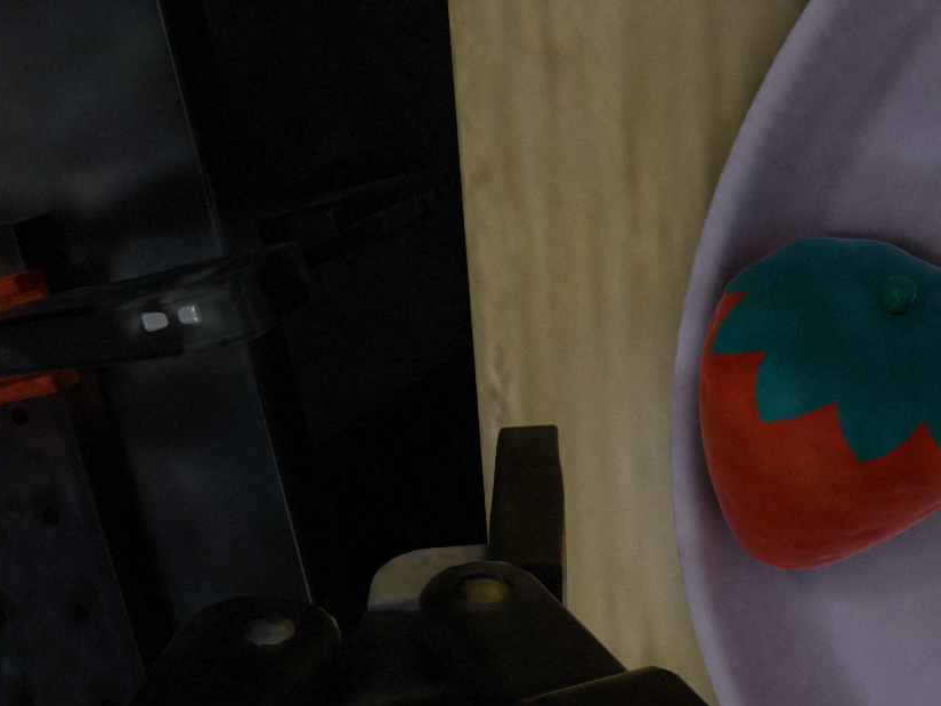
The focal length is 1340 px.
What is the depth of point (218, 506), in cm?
31.3
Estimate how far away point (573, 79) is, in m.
0.217
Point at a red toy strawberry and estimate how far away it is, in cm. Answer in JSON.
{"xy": [838, 464], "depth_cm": 17.5}
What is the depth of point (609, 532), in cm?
24.1
